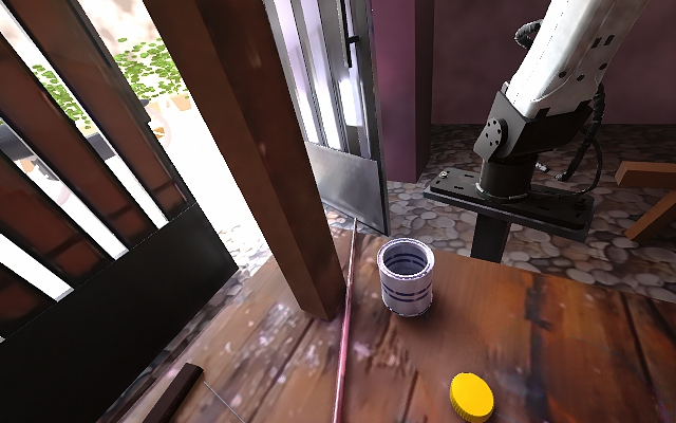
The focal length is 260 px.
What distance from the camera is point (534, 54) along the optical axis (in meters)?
0.246

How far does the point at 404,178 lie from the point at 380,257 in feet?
5.110

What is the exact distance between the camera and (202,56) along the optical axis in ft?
0.459

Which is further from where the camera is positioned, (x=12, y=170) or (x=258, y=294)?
(x=12, y=170)

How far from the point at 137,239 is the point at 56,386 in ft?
1.533

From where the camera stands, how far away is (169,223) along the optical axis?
988 millimetres

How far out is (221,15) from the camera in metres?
0.133

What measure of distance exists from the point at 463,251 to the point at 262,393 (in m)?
1.178

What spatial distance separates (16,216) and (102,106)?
0.366 meters

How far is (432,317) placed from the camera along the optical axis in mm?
270

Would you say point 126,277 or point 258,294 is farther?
point 126,277

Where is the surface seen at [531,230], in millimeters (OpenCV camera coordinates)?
(937, 89, 1238)

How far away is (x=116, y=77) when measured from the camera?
78.8 cm

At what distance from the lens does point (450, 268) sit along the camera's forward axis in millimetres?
314

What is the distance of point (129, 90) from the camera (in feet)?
2.691

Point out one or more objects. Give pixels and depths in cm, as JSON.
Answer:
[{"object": "slatted gate", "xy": [104, 322], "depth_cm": 84.9}, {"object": "long thin rod", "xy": [344, 333], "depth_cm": 26.6}, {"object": "yellow bottle cap", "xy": [466, 389], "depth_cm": 20.5}, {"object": "blue striped white can", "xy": [408, 278], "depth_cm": 24.1}, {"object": "knife", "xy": [181, 391], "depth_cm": 24.7}]

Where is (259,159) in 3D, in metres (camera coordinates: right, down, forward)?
(-0.052, -0.035, 0.171)
